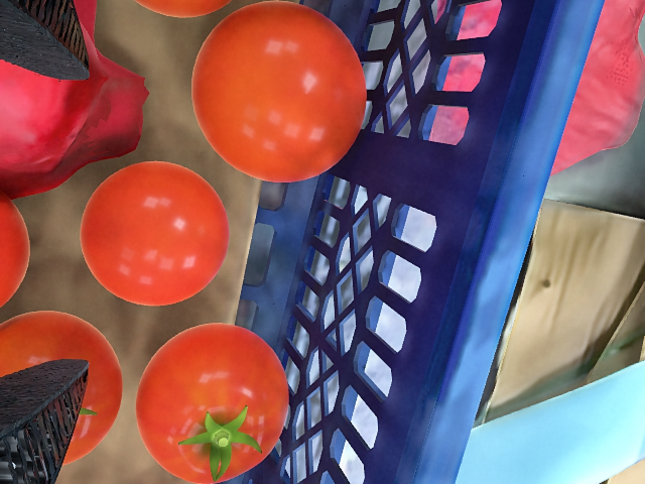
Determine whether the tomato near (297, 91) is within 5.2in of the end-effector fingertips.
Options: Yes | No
Yes
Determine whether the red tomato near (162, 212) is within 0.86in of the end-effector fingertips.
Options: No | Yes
No
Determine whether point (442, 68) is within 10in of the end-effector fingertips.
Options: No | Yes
Yes
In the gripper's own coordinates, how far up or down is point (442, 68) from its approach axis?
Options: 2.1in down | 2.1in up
2.1in up
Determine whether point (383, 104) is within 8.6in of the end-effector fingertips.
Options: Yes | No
Yes
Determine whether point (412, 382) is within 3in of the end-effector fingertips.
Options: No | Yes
No
